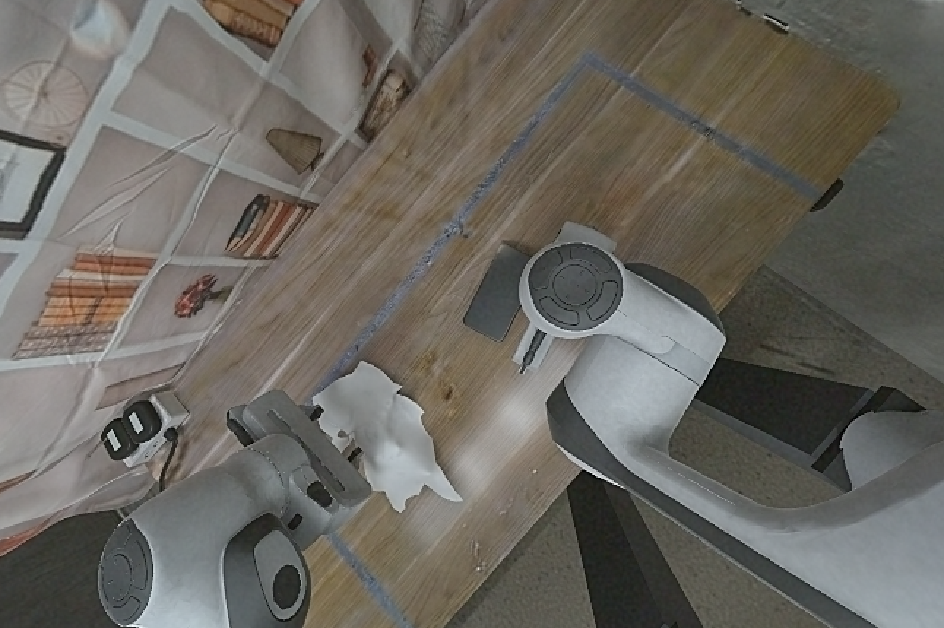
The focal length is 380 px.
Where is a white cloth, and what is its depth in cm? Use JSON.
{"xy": [389, 425], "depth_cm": 70.9}
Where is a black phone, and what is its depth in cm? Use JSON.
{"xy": [500, 311], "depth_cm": 69.3}
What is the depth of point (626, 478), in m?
0.278
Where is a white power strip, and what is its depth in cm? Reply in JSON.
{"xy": [133, 428], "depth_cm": 76.9}
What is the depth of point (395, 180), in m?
0.802
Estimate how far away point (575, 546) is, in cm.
143.8
